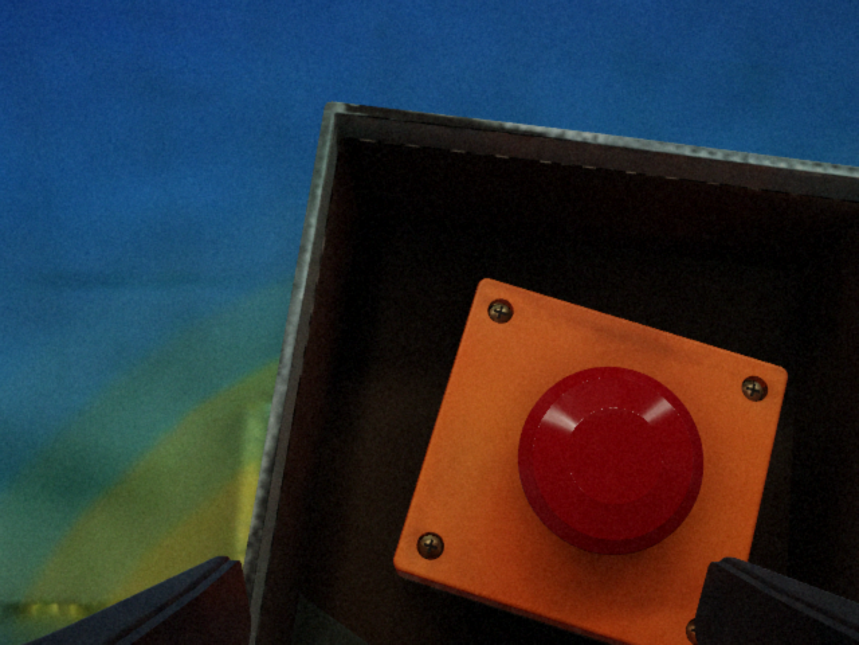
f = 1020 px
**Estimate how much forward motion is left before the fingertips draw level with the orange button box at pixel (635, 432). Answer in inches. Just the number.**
3.4

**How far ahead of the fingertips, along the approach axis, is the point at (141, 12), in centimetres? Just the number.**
26.7

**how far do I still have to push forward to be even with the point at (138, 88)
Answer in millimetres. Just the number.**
246

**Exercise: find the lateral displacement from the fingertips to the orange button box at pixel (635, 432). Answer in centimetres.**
right 3.9

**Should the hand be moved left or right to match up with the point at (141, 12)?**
left

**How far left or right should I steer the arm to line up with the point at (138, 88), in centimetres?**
left 10.1

